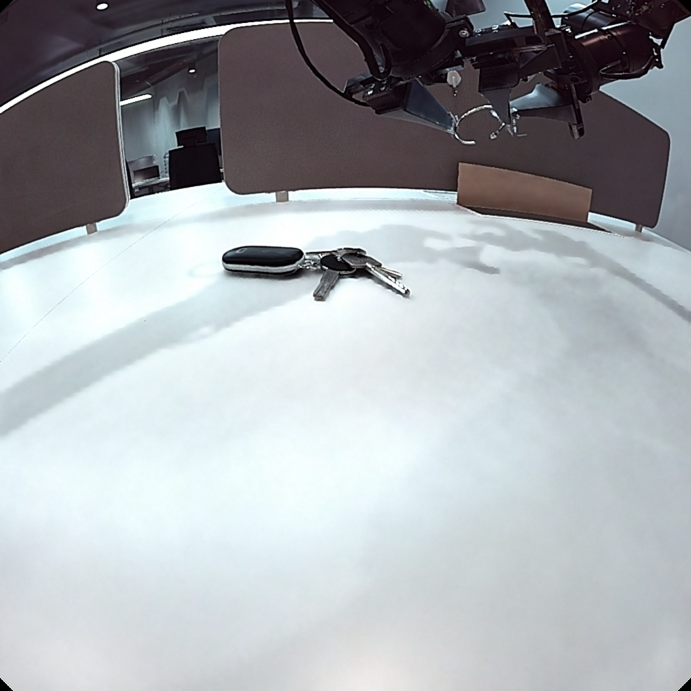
What's the spatial distance between the cable hatch lid located at (493, 189) and the point at (354, 508)? Use mm. Reply in plain English.
=> 638 millimetres or so.
Give me the depth of the cable hatch lid located at (493, 189). Use mm. Reply in plain English.
=> Approximately 543 millimetres.
Guess how far the point at (62, 167) is from the lens. Use mm. Reply in plain English.
=> 405 millimetres, roughly.
From the camera, how far is the point at (238, 536)? Use mm. Reply in plain English.
=> Roughly 77 millimetres from the viewpoint.
Can you tell how far the point at (355, 283) is from the camera? Use mm. Reply in plain English.
=> Looks like 221 millimetres.
the point at (322, 430) vs the point at (354, 508), which is further away
Reply in plain English.
=> The point at (322, 430), it's more distant.
Is the point at (191, 333) at a shallower depth than the point at (407, 116)?
=> yes
The point at (407, 116) to the point at (238, 536), how far? Use mm. Reply in plain English.
=> Close to 292 millimetres.
